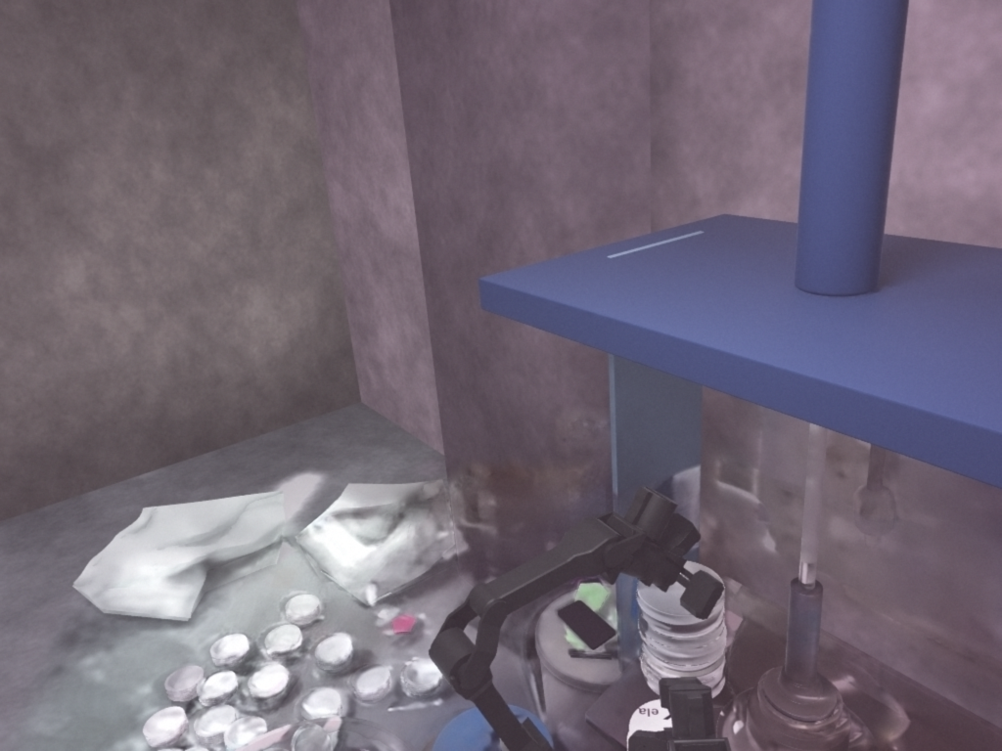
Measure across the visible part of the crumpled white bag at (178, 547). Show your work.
True span ≈ 42.4 cm
Edges: (173, 504), (188, 619)
Span in the image = √((188 − 173)² + (619 − 504)²) = 116 px
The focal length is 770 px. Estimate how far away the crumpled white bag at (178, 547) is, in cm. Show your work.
Distance = focal length × true span ÷ span in the image = 770 × 42.4 ÷ 116 = 281.4 cm
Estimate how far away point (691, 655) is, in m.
1.345
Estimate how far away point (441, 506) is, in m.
2.803
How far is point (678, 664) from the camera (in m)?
1.355
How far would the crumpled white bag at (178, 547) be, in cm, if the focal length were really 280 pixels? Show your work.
Distance = focal length × true span ÷ span in the image = 280 × 42.4 ÷ 116 = 102.3 cm
